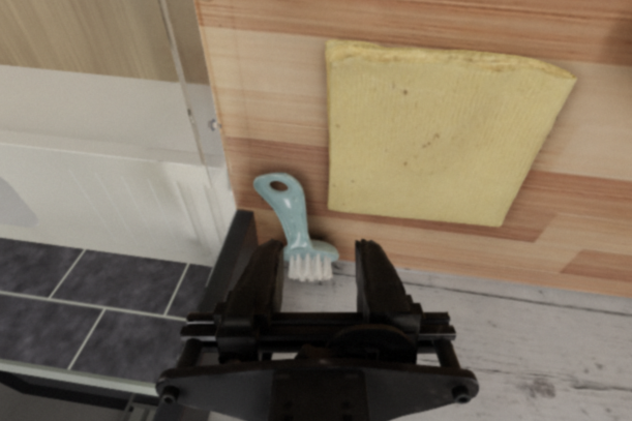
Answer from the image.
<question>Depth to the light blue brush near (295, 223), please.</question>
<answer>It's about 233 millimetres away.</answer>
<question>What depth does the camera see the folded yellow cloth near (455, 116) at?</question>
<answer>Roughly 162 millimetres.</answer>
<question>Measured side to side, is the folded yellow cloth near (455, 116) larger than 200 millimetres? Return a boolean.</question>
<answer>False</answer>
